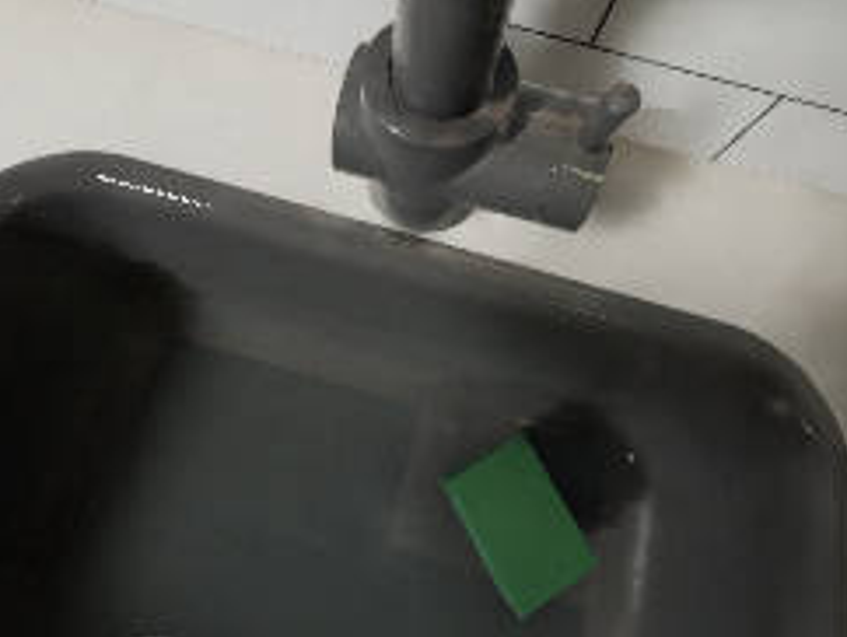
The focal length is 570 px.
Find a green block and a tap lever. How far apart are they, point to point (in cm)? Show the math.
Green block: at (523, 519), depth ≈ 15.8 cm
Tap lever: at (575, 180), depth ≈ 12.5 cm
Offset across the image ≈ 9.0 cm
Depth offset = 15.8 - 12.5 = 3.3 cm
Straight-line distance = sqrt(offset across the image^2 + depth offset^2) = sqrt(9.0^2 + 3.3^2) = 9.6 cm
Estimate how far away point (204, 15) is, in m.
0.170
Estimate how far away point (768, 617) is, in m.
0.140
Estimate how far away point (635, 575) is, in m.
0.183
